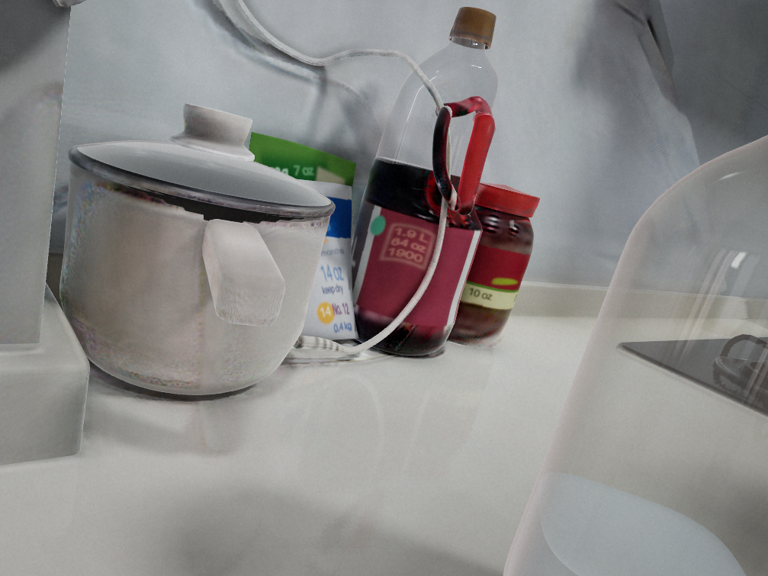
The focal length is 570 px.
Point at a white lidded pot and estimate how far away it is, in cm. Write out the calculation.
Location: (190, 290)
Endpoints: (61, 265), (305, 315)
Span in the image = √((305 − 61)² + (315 − 265)²) = 249 px
Real span ≈ 14.9 cm
Distance = focal length × real span ÷ span in the image = 570 × 14.9 ÷ 249 = 34.1 cm
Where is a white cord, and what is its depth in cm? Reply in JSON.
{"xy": [326, 344], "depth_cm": 44.3}
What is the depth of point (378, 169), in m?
0.497
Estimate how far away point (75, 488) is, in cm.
25.7
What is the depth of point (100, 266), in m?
0.316
